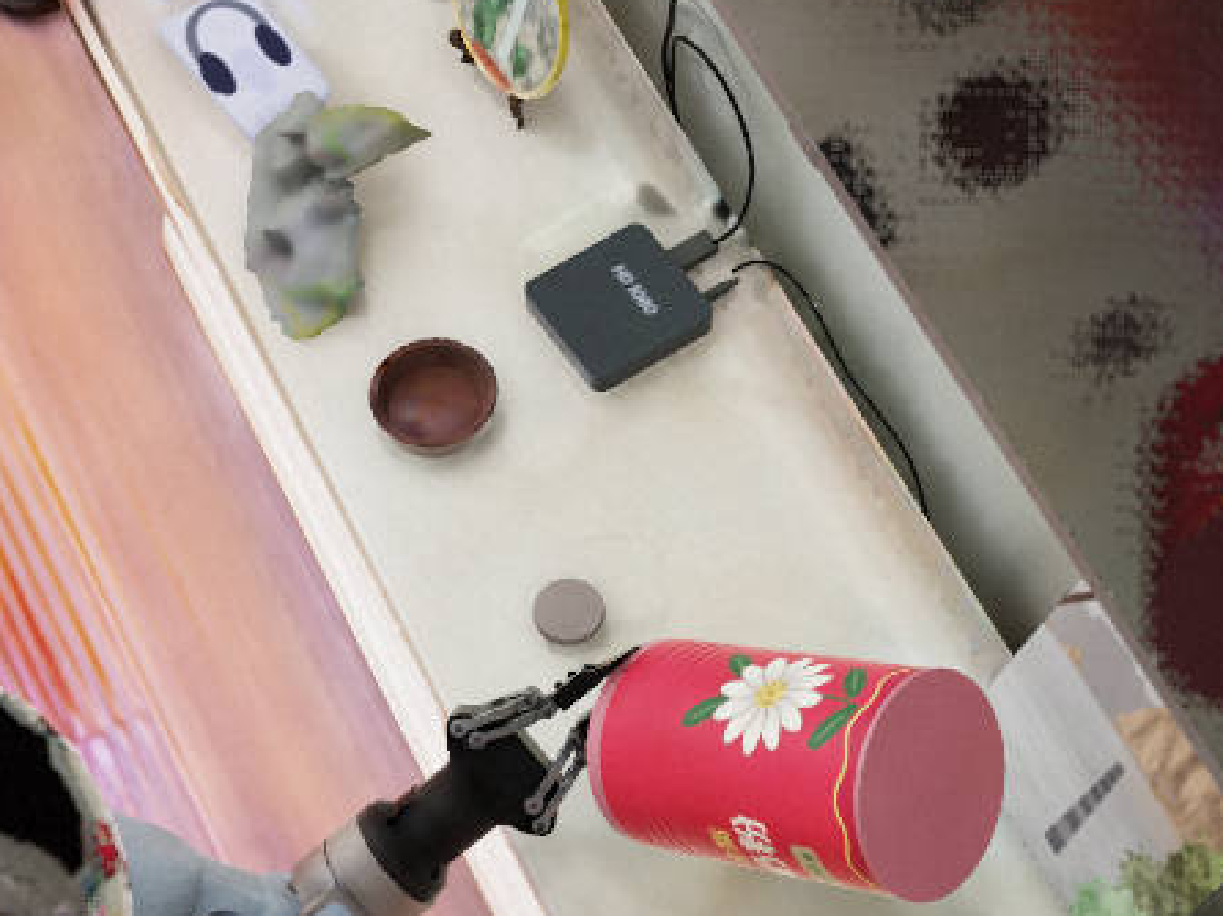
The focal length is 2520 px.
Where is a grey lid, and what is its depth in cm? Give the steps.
Position in the image: (566, 623)
Edge pixels: (532, 612), (605, 612)
Size in the image = 605 - 532 = 73 px
Physical size ≈ 4.8 cm
Depth = focal length · physical size / size in the image = 2520 · 4.8 / 73 = 165.7 cm
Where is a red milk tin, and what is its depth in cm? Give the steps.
Position in the image: (843, 802)
Edge pixels: (587, 746), (1003, 793)
Size in the image = √((1003 - 587)² + (793 - 746)²) = 419 px
Physical size ≈ 24.4 cm
Depth = focal length · physical size / size in the image = 2520 · 24.4 / 419 = 146.7 cm
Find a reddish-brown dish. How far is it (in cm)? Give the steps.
Position in the image: (437, 374)
Edge pixels: (389, 441), (479, 351)
Size in the image = √((479 - 389)² + (441 - 351)²) = 127 px
Physical size ≈ 9.2 cm
Depth = focal length · physical size / size in the image = 2520 · 9.2 / 127 = 182.6 cm
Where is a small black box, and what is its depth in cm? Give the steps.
Position in the image: (612, 333)
Edge pixels: (554, 343), (721, 248)
Size in the image = √((721 - 554)² + (343 - 248)²) = 192 px
Physical size ≈ 14.3 cm
Depth = focal length · physical size / size in the image = 2520 · 14.3 / 192 = 187.7 cm
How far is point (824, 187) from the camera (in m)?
1.776
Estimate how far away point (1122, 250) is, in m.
1.130
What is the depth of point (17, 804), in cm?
75.9
